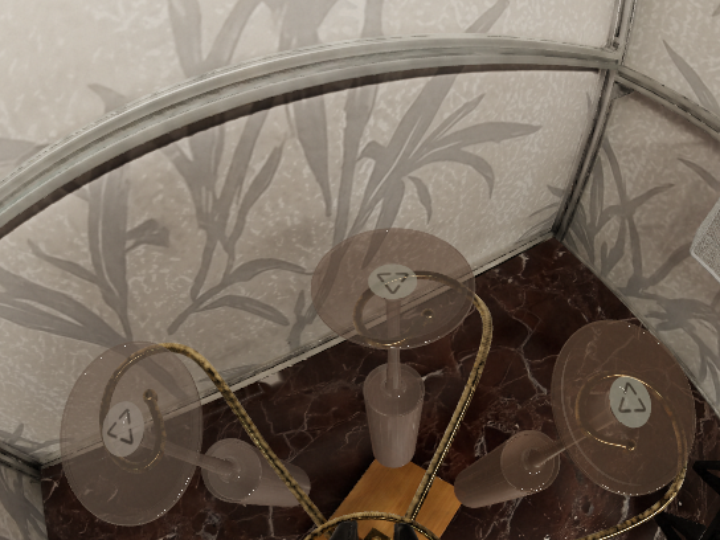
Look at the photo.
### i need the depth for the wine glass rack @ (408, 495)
Around 33.2 centimeters

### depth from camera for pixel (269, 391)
Around 45.8 centimeters

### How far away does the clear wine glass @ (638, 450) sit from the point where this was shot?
Around 7.7 centimeters

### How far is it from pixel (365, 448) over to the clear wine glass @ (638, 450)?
Around 36.9 centimeters

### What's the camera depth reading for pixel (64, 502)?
Around 31.3 centimeters

